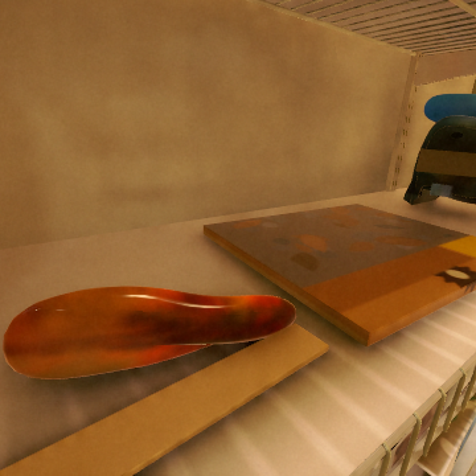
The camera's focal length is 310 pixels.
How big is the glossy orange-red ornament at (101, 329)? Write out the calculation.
Physical span ≈ 13.1 cm
Endpoints: (2, 346), (285, 299)
Span in pixels = √((285 - 2)² + (346 - 299)²) = 287 px
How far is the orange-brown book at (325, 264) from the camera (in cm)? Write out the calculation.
Physical span ≈ 22.6 cm
Endpoints: (203, 231), (454, 300)
Span in pixels = √((454 - 203)² + (300 - 231)²) = 260 px
Depth = focal length · physical span / span in pixels = 310 · 22.6 / 260 = 26.9 cm
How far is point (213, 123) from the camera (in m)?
0.373
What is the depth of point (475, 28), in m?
0.421
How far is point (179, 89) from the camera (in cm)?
33.7
